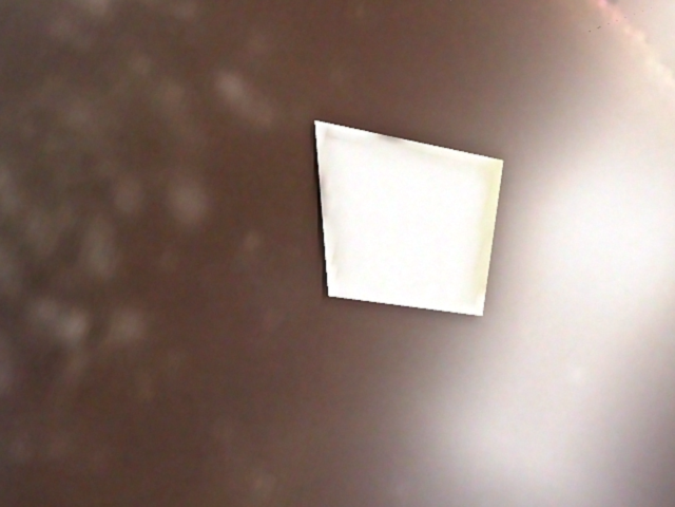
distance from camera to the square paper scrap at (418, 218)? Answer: Approximately 9.3 inches.
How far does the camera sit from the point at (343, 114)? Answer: Approximately 9.3 inches.
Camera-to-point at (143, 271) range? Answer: Approximately 9.2 inches.
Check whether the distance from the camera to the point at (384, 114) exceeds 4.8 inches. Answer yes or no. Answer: Yes.
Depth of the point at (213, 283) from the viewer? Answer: Approximately 9.3 inches.
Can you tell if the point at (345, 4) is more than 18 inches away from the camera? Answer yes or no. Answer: No.
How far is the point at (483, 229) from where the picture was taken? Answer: Approximately 9.3 inches.
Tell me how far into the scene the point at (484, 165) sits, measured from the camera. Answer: Approximately 9.3 inches.
